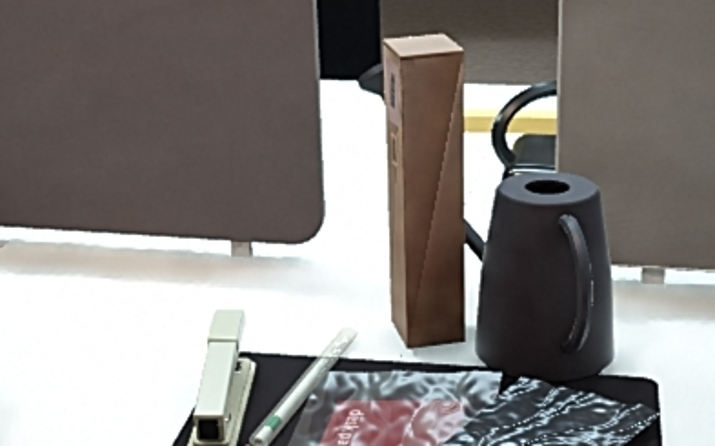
Relative to the camera, the brown cardboard box @ x=435, y=66 sits at a depth of 1.13 m.
The black container @ x=561, y=295 has a depth from the camera of 1.13 m.
The beige stapler @ x=222, y=430 lies at roughly 1.06 m from the camera.
From the look of it, the shiny dark bag @ x=535, y=423 is 1.06 m from the camera.
